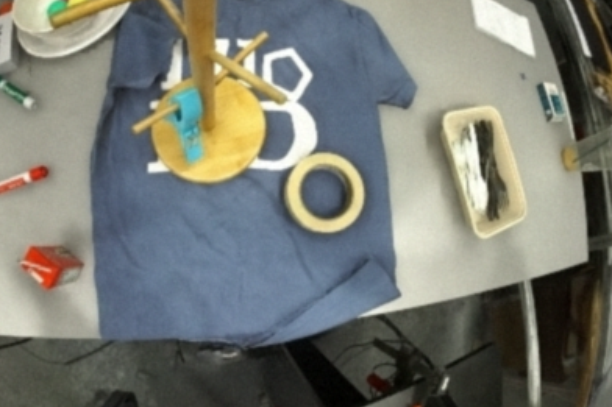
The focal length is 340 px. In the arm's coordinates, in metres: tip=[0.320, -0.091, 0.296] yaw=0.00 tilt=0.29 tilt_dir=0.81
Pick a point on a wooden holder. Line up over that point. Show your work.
Wooden holder: at (225, 144)
Going straight down, the gripper lands at: (233, 278)
Offset right in the image ≈ -0.015 m
Offset up in the image ≈ 0.185 m
Image right, in the arm's axes = (cos(yaw), sin(yaw)) = (cos(0.00), sin(0.00)) = (1.000, 0.000)
Image up, in the arm's axes = (-sin(yaw), cos(yaw)) = (0.000, 1.000)
Move = offset right × image right + offset up × image up = -0.015 × (1.000, 0.000) + 0.185 × (0.000, 1.000) = (-0.015, 0.185) m
New position = tip + move = (0.320, -0.091) + (-0.015, 0.185) = (0.305, 0.094) m
Distance to move = √((-0.015)² + 0.185²) = 0.186 m
Lined up to begin with (within 0.02 m)? 0.186 ≥ 0.02, so no
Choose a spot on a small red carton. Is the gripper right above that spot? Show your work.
Small red carton: at (53, 258)
Going straight down, the gripper lands at: (233, 278)
Offset right in the image ≈ -0.236 m
Offset up in the image ≈ 0.025 m
Image right, in the arm's axes = (cos(yaw), sin(yaw)) = (cos(0.00), sin(0.00)) = (1.000, 0.000)
Image up, in the arm's axes = (-sin(yaw), cos(yaw)) = (0.000, 1.000)
Move = offset right × image right + offset up × image up = -0.236 × (1.000, 0.000) + 0.025 × (0.000, 1.000) = (-0.236, 0.025) m
New position = tip + move = (0.320, -0.091) + (-0.236, 0.025) = (0.084, -0.066) m
Distance to move = √((-0.236)² + 0.025²) = 0.237 m
Lined up (within 0.02 m)? 0.237 ≥ 0.02, so no
